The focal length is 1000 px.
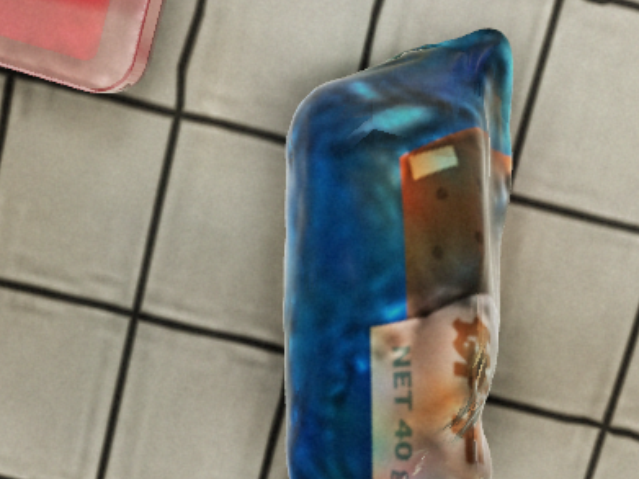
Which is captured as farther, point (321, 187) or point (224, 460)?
point (224, 460)

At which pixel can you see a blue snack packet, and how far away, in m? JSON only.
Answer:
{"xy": [389, 146], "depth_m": 0.185}

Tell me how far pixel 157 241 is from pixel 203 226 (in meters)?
0.01

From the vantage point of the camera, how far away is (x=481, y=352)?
0.19 metres

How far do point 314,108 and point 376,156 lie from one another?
0.02 metres

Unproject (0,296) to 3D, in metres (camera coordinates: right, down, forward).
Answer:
(-0.074, 0.013, 0.235)

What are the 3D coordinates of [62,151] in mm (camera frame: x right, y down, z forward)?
(-58, -20, 229)

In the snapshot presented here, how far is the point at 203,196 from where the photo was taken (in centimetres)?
22.9

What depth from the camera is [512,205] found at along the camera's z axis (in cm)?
22.5

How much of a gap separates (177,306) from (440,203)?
0.08m

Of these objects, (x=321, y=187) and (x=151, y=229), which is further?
(x=151, y=229)

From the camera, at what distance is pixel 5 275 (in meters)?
0.23

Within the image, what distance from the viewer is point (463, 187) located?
186 millimetres

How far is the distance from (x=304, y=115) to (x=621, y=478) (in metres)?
0.12

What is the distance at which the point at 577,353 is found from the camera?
230 millimetres

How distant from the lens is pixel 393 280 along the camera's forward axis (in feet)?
0.61

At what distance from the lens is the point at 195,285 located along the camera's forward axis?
0.23 m

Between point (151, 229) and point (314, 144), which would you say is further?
point (151, 229)
